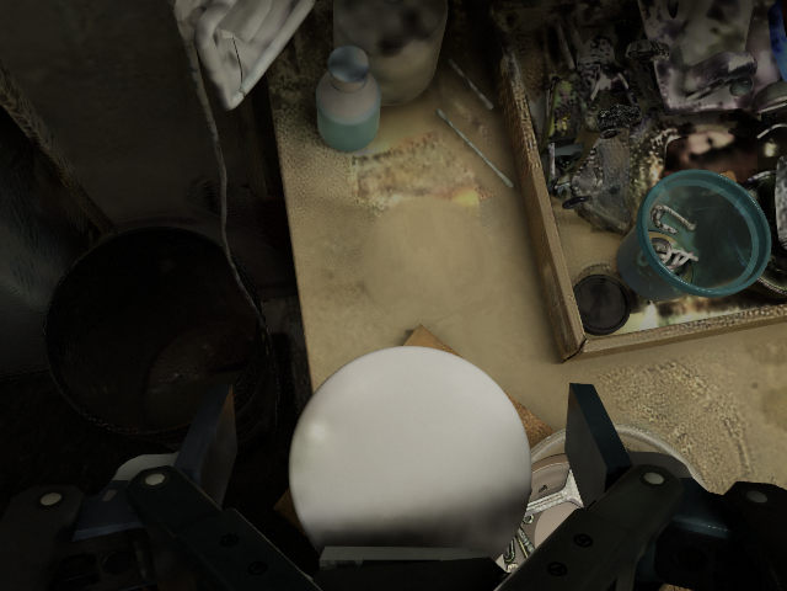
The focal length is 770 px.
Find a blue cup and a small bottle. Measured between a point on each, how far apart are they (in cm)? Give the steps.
Blue cup: pixel (739, 230), depth ≈ 46.3 cm
Small bottle: pixel (351, 124), depth ≈ 47.7 cm
Gap across the image ≈ 24.3 cm
Depth gap = 47.7 − 46.3 = 1.4 cm
Straight-line distance = √(gap across the image² + depth gap²) = √(24.3² + 1.4²) = 24.3 cm
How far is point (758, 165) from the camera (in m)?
0.524
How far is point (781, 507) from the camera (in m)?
0.147
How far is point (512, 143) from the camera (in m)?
0.513
